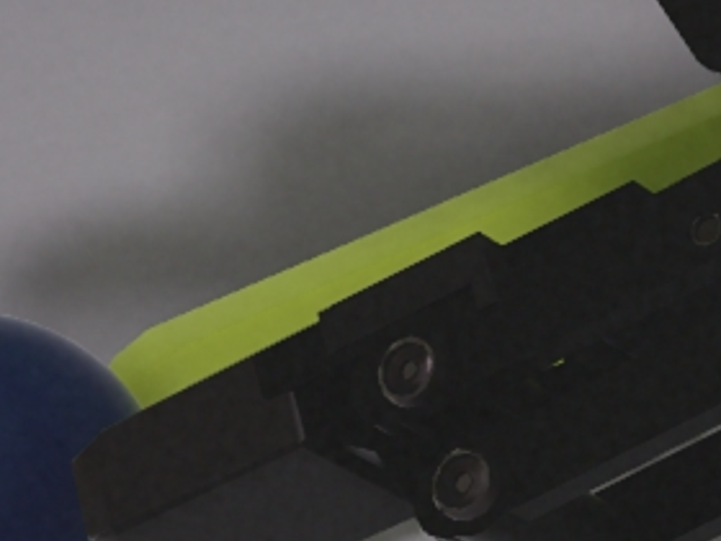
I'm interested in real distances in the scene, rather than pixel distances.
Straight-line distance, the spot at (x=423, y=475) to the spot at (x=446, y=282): 14 mm.
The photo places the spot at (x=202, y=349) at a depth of 418 mm.
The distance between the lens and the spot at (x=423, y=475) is 354 mm.
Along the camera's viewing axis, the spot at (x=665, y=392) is 346 mm out.
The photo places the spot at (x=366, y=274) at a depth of 423 mm.
